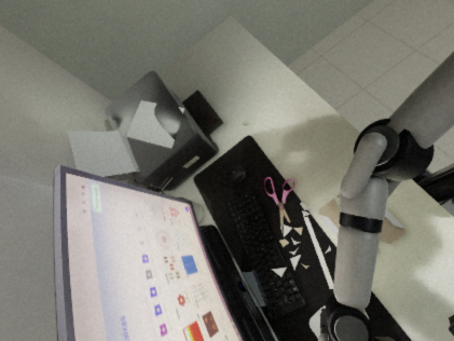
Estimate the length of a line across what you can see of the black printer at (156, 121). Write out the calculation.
True size ≈ 42.1 cm
Opposite edges: (129, 87), (195, 171)
Apparent size = √((195 - 129)² + (171 - 87)²) = 107 px
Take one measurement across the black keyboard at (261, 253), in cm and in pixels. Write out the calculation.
True size ≈ 10.3 cm
Opposite edges: (249, 259), (280, 246)
Apparent size = √((280 - 249)² + (259 - 246)²) = 34 px
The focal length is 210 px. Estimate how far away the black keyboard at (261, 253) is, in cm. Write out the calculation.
Depth = focal length × true size / apparent size = 210 × 10.3 / 34 = 63.6 cm
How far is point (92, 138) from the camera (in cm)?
68.5
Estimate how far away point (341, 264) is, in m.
0.339
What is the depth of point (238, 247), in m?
0.675
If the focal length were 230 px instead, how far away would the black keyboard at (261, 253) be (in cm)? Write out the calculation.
Depth = focal length × true size / apparent size = 230 × 10.3 / 34 = 69.7 cm
